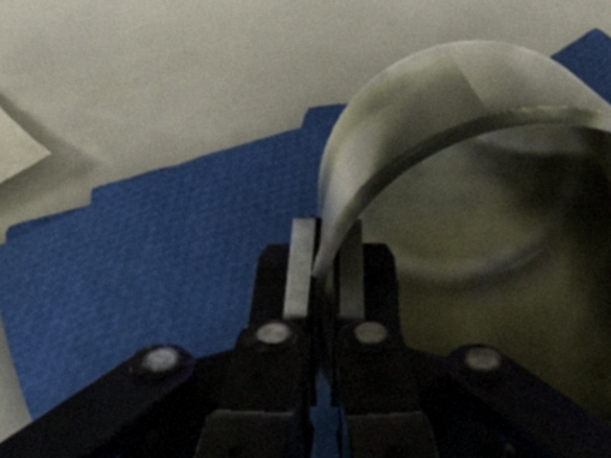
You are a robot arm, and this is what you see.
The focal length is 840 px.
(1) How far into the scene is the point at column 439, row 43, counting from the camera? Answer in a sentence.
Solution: That's 0.371 meters.
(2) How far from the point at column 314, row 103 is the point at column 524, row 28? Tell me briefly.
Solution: About 0.117 meters apart.
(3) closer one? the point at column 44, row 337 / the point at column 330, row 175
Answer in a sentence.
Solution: The point at column 330, row 175 sits closer.
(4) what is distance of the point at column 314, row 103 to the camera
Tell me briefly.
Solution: About 0.332 meters from the camera.
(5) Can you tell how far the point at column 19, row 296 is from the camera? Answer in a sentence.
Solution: I'd say 0.240 meters.
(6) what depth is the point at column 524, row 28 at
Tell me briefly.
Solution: Estimated at 0.381 meters.
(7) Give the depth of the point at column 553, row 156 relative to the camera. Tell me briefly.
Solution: 0.219 meters from the camera.
